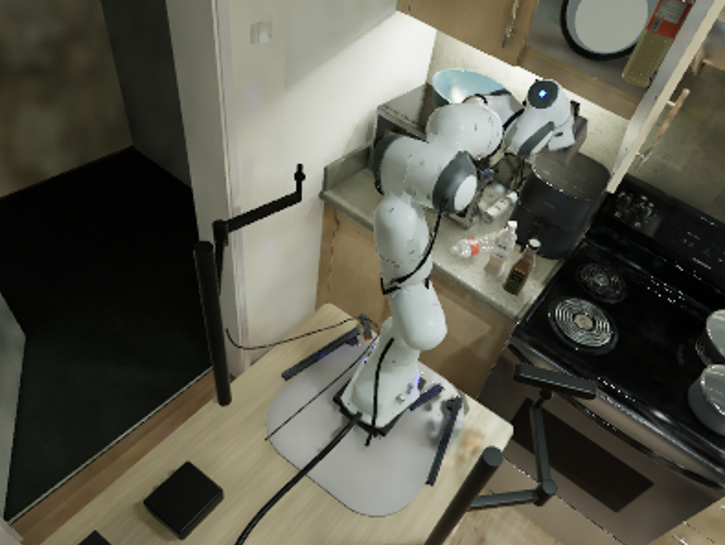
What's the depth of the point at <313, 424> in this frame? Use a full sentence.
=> From where the picture was taken, the point at <313, 424> is about 1.37 m away.
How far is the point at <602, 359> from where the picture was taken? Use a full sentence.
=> Measured from the camera, the point at <602, 359> is 1.51 m away.
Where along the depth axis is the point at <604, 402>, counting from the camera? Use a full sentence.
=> Looking through the camera, the point at <604, 402> is about 1.48 m away.
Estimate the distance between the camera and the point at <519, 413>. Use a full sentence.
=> The point at <519, 413> sits 1.75 m from the camera.
